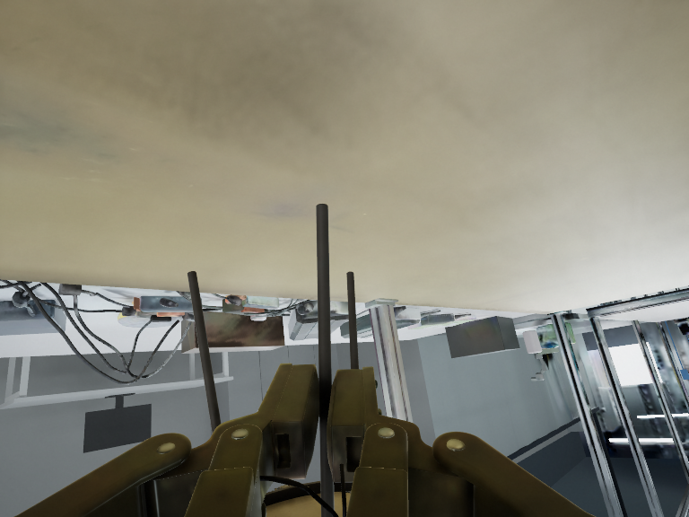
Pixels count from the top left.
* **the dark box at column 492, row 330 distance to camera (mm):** 1643
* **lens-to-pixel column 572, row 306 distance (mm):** 1594
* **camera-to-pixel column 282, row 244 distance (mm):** 470
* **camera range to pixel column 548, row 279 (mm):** 936
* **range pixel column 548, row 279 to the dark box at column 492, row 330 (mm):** 762
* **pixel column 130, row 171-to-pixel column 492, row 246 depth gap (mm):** 314
